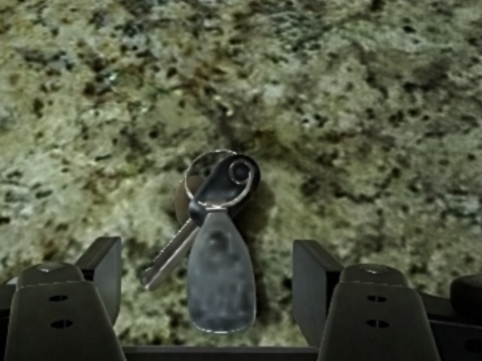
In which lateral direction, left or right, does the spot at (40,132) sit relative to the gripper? left
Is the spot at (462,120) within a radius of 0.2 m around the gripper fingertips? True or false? true
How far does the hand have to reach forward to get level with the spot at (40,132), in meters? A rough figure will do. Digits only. 0.06
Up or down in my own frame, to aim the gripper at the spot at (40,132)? up
